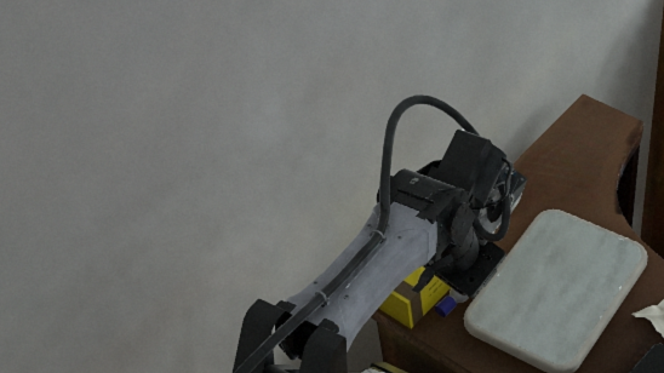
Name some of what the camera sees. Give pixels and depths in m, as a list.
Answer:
- rounded rectangular slab (565,256): 1.536 m

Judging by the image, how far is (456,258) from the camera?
1.252 meters

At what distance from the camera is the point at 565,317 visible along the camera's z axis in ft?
4.828

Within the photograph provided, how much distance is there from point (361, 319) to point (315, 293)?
0.060 metres

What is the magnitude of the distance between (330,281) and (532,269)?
0.549m

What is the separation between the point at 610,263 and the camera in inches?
59.81

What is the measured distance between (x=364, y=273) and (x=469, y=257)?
0.791ft

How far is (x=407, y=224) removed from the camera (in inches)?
43.89

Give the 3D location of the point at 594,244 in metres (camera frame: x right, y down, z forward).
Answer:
(0.340, 0.075, 1.543)

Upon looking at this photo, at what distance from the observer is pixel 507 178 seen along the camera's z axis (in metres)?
1.243

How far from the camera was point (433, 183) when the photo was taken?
1.161 meters

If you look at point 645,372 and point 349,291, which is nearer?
point 349,291

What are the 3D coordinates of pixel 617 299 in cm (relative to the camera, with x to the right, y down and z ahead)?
(35.5, 14.1, 148.1)

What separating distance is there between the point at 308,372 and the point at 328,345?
30 mm

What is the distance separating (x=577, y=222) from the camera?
5.155 feet

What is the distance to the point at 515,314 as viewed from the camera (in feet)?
4.871

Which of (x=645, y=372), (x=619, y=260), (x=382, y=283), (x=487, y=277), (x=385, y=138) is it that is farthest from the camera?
(x=619, y=260)

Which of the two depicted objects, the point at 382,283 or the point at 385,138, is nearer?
the point at 382,283
